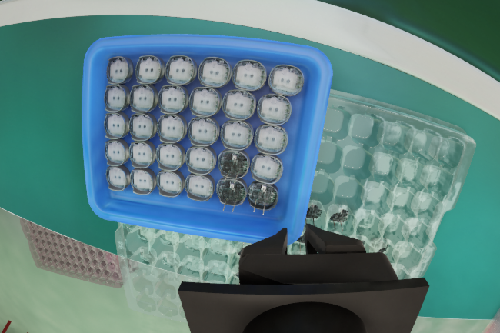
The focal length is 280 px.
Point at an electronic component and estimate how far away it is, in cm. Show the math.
Location: (261, 193)
Edges: (249, 196), (273, 201)
Span in the image = sqrt((273 - 249)**2 + (201 - 196)**2) = 25 px
Real span ~ 2.2 cm
Distance = focal length * real span / span in the image = 280 * 2.2 / 25 = 24.6 cm
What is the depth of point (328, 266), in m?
0.121
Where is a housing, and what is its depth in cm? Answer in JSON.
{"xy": [148, 177], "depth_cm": 24.5}
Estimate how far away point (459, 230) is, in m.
0.307
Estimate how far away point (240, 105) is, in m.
0.221
